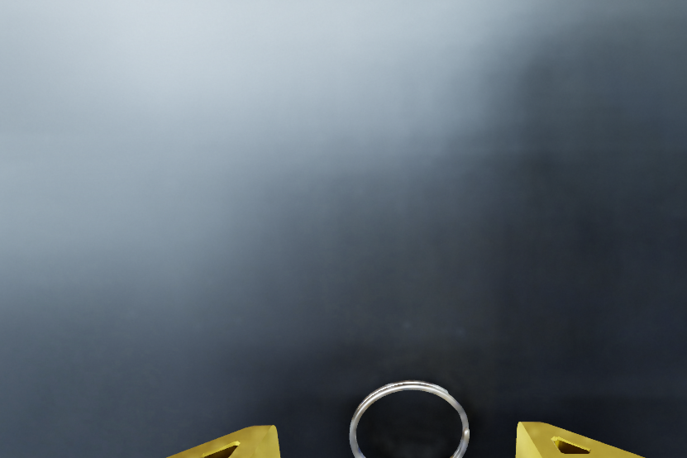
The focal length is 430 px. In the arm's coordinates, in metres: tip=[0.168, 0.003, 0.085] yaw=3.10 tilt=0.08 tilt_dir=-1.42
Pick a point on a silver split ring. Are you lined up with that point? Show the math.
Silver split ring: pixel (361, 408)
Going straight down, the gripper lands at: (398, 390)
Error right in the picture ≈ -0.008 m
Error up in the picture ≈ -0.001 m
Picture right, in the arm's axes = (cos(yaw), sin(yaw)) = (cos(3.10), sin(3.10)) = (-0.999, 0.042)
Picture up, in the arm's axes = (-sin(yaw), cos(yaw)) = (-0.042, -0.999)
Move = error right · picture right + error up · picture up = -0.008 · (-0.999, 0.042) + (-0.001) · (-0.042, -0.999) = (0.008, 0.001) m
New position = tip + move = (0.168, 0.003) + (0.008, 0.001) = (0.176, 0.004) m
Distance to move = √(0.008² + 0.001²) = 0.008 m
Lined up (within 0.02 m)? 0.008 < 0.02, so yes
